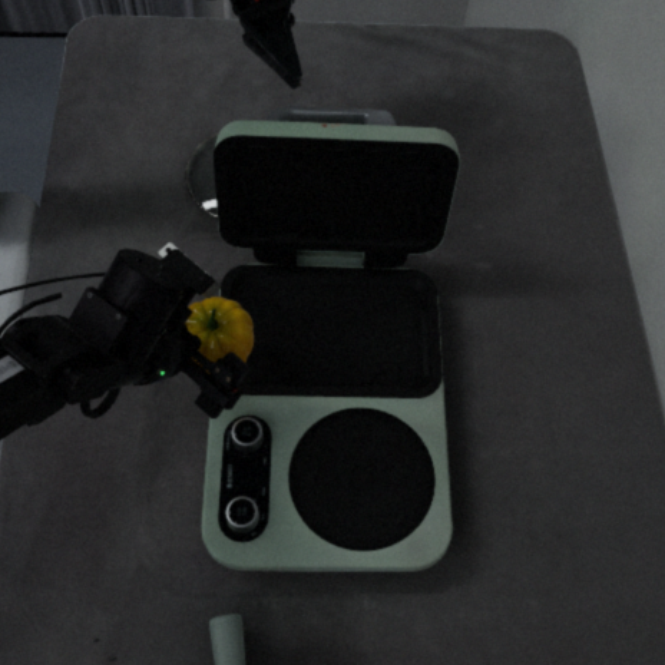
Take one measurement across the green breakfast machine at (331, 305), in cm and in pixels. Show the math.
Real size ≈ 48.8 cm
Endpoints: (326, 571), (335, 109)
Apparent size = √((335 − 326)² + (571 − 109)²) = 462 px
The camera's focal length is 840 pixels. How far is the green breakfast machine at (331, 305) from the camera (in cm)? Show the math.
Depth = focal length × real size / apparent size = 840 × 48.8 / 462 = 88.7 cm
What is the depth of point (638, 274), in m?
1.089
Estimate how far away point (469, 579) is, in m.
0.906
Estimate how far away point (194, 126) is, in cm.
116.8
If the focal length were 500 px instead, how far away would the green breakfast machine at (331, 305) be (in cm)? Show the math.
Depth = focal length × real size / apparent size = 500 × 48.8 / 462 = 52.8 cm
